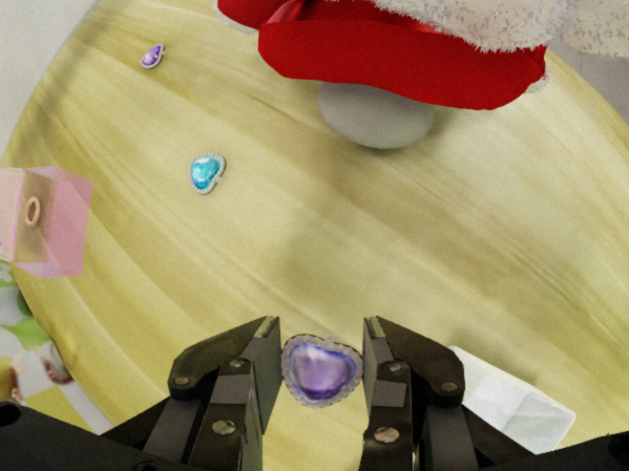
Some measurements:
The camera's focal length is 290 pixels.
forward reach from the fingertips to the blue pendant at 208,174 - 9.2 centimeters
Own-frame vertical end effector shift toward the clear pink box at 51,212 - up
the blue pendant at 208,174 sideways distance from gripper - 8.9 centimeters to the left
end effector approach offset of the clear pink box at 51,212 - 5.4 centimeters
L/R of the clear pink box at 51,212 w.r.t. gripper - left
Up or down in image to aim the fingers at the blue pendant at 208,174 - up
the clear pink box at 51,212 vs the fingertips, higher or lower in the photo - higher
